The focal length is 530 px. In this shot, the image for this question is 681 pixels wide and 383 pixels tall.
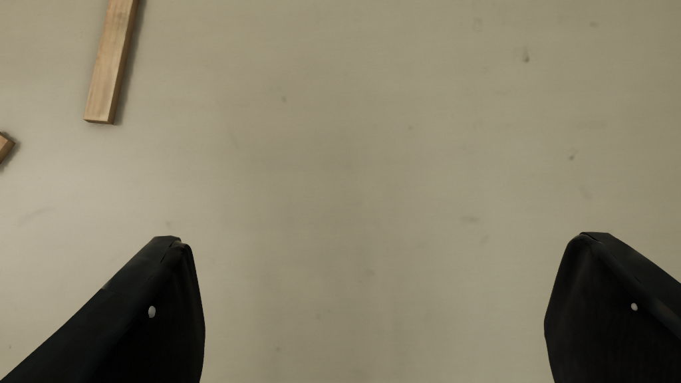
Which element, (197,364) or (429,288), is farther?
(429,288)

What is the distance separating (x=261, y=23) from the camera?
0.344 m

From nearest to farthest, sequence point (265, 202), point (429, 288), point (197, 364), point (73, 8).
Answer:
point (197, 364) < point (429, 288) < point (265, 202) < point (73, 8)

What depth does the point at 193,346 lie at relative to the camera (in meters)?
0.077

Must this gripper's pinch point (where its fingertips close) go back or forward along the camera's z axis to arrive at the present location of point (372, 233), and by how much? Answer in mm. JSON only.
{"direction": "forward", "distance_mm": 225}

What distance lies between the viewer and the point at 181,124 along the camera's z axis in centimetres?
33.9

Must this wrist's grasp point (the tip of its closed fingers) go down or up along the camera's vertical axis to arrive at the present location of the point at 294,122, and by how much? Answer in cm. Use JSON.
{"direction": "up", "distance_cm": 5.7}

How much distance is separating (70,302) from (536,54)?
1.058 ft

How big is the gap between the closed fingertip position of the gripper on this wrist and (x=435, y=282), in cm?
22.4

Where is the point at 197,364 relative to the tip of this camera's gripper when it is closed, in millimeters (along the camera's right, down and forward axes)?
(-27, 13, -3)

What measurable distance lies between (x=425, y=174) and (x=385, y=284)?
6.9 cm

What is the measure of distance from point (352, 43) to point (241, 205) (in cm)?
12.3

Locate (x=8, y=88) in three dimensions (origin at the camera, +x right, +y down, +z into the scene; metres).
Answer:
(-0.228, -0.071, 0.362)

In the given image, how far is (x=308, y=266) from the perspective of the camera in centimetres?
31.1

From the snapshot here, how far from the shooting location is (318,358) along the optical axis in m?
0.300

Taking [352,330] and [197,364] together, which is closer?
[197,364]

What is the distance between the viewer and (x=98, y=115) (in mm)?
340

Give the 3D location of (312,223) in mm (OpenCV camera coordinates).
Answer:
(-16, 19, 315)

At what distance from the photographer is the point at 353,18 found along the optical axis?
0.336 m

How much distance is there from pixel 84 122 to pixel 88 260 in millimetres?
92

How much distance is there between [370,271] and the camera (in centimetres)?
30.5

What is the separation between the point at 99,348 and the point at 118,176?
0.308 meters

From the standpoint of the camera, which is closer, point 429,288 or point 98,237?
point 429,288

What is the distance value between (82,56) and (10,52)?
56 millimetres

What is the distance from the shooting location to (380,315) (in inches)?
11.81

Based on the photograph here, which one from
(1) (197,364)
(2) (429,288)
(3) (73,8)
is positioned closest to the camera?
(1) (197,364)

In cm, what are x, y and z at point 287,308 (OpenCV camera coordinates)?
(-3.1, 6.8, 30.8)
